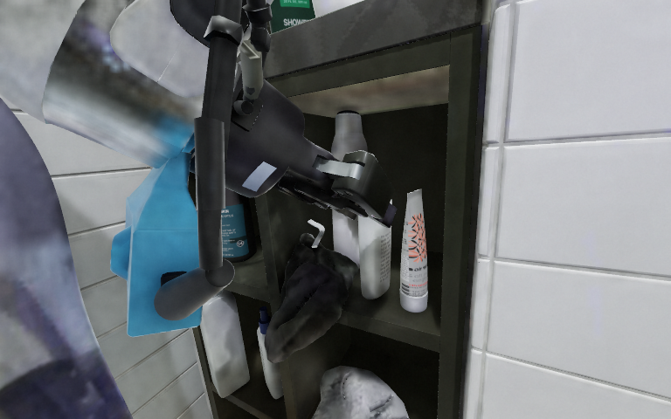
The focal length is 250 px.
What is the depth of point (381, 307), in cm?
27.8
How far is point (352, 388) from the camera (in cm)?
35.2
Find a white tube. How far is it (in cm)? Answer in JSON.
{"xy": [411, 255], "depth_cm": 25.0}
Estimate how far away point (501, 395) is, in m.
0.18
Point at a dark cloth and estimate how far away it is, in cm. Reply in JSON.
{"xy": [303, 319], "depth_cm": 26.7}
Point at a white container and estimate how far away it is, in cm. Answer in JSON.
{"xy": [372, 288], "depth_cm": 28.5}
